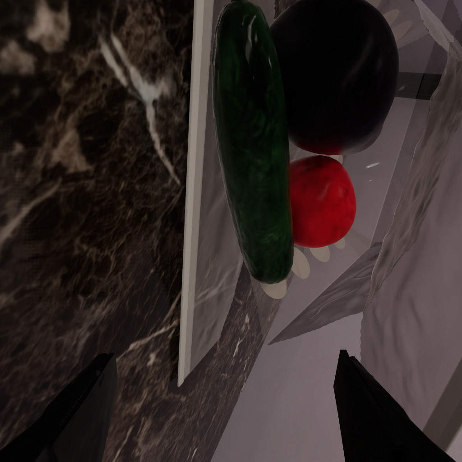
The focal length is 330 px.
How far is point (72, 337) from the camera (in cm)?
13.1
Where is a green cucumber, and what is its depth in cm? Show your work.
Pixel: (255, 171)
Endpoints: (216, 145), (288, 139)
Size in the image = sqrt((288 - 216)^2 + (145 - 139)^2) = 72 px
Real size ≈ 3.5 cm
Depth = focal length * real size / size in the image = 330 * 3.5 / 72 = 16.0 cm
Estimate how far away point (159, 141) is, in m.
0.14
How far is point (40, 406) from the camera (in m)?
0.13
